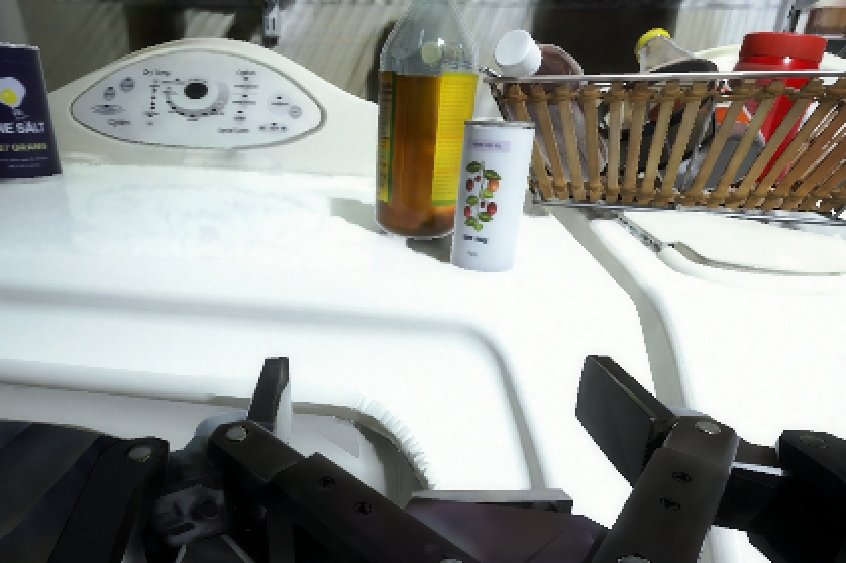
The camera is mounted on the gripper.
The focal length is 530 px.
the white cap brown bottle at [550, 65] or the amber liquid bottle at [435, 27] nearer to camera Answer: amber liquid bottle
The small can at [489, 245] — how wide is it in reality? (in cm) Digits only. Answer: 3.9
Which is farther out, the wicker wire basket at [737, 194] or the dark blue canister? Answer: dark blue canister
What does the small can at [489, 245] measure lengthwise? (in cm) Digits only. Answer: 8.7
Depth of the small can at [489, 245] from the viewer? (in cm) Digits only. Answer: 31.9
